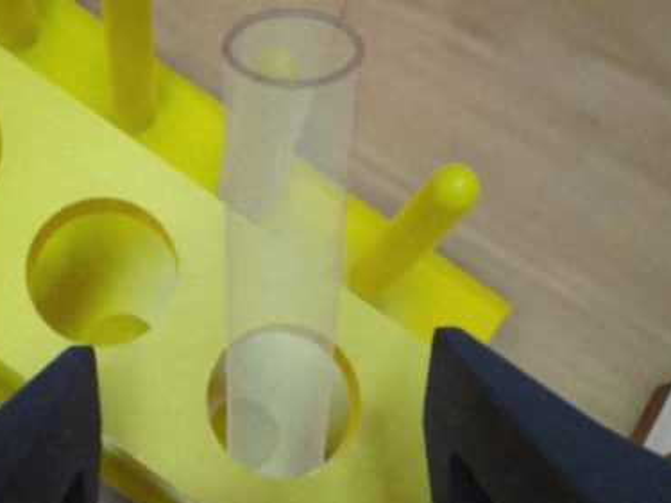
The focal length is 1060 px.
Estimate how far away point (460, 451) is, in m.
0.105
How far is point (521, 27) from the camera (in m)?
0.263
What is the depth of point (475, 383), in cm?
9.9
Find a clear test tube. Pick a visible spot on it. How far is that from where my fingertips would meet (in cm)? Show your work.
Where the fingertips would meet: pixel (261, 380), depth ≈ 12.4 cm
Clear test tube: pixel (283, 222), depth ≈ 12.2 cm
Forward = object depth - fingertip depth = 12.2 - 12.4 = -0.2 cm
Right of the fingertips ≈ 0.2 cm
Down from the fingertips ≈ -1.8 cm
Straight-line distance = sqrt(forward^2 + right^2 + down^2) = sqrt((-0.2)^2 + 0.2^2 + (-1.8)^2) = 1.8 cm
